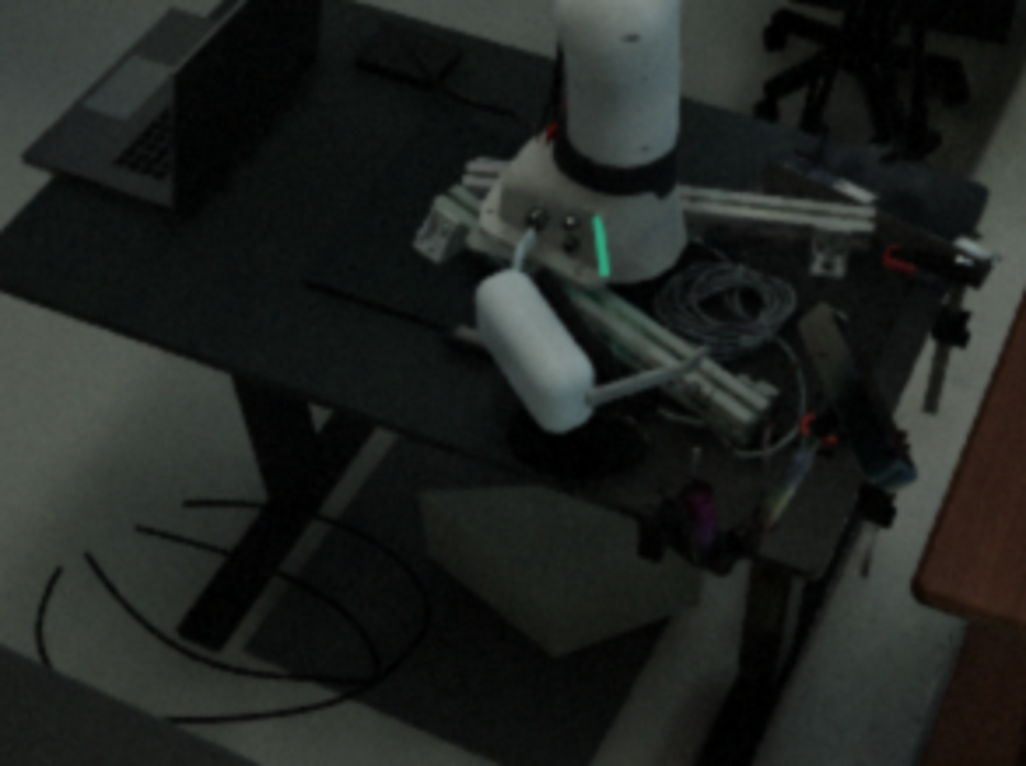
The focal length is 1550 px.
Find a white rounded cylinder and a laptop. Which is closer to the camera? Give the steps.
White rounded cylinder: at (544, 316), depth ≈ 145.4 cm
Laptop: at (180, 120), depth ≈ 163.4 cm
Depths: 145.4 < 163.4
Answer: white rounded cylinder
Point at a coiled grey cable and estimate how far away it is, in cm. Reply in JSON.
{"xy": [719, 334], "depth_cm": 161.8}
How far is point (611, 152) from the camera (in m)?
1.504
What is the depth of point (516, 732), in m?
2.181
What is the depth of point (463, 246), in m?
1.713
